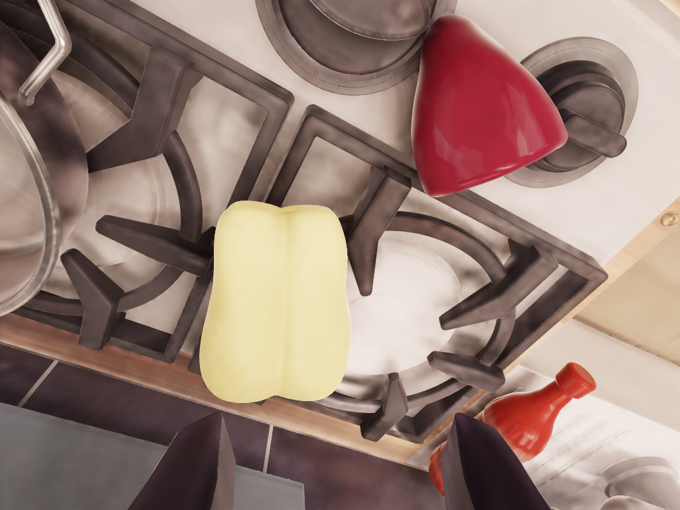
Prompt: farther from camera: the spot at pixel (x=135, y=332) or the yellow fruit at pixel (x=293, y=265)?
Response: The spot at pixel (x=135, y=332)

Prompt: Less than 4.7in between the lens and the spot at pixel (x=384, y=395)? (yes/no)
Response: No

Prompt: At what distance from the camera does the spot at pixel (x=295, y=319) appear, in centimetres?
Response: 10.3cm

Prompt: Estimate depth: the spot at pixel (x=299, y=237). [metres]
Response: 0.102m

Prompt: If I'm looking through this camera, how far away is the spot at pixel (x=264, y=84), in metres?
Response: 0.119m

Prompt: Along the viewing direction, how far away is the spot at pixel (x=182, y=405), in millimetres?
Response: 227mm

